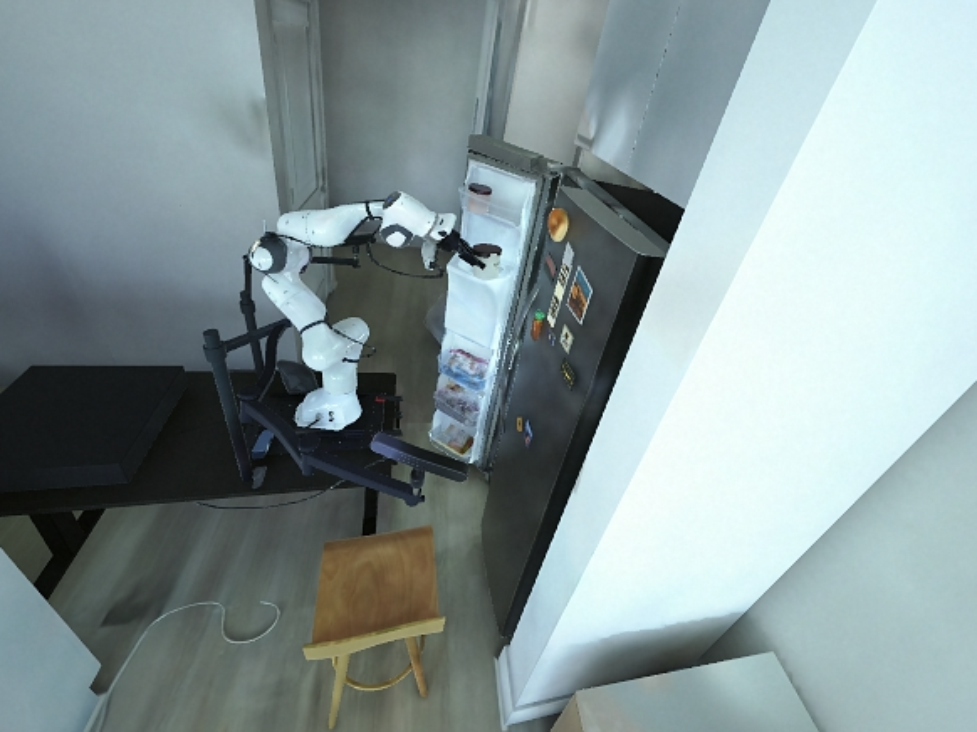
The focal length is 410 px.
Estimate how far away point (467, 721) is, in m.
1.519
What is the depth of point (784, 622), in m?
1.316
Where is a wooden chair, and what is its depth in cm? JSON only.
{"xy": [388, 590], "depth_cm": 129.0}
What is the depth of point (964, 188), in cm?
58.5
